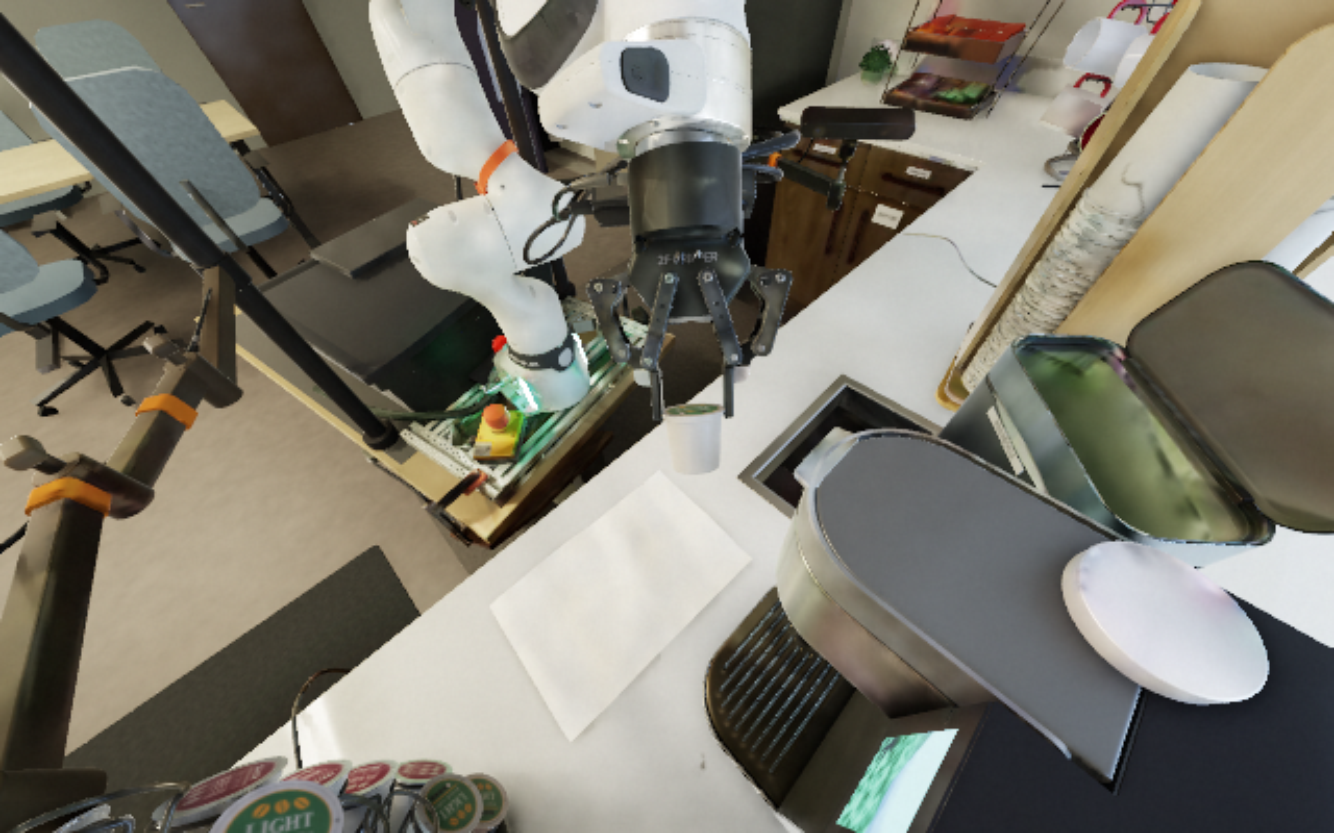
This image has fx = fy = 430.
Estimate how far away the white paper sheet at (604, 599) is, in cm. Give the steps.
Real size ≈ 28.2 cm
Endpoints: (529, 674), (698, 506)
Apparent size = sqrt((698 - 529)^2 + (674 - 506)^2) = 238 px
Distance = focal length * real size / apparent size = 430 * 28.2 / 238 = 50.9 cm
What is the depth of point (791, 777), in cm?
38.2
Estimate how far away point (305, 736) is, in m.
0.458
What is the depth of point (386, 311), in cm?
84.0
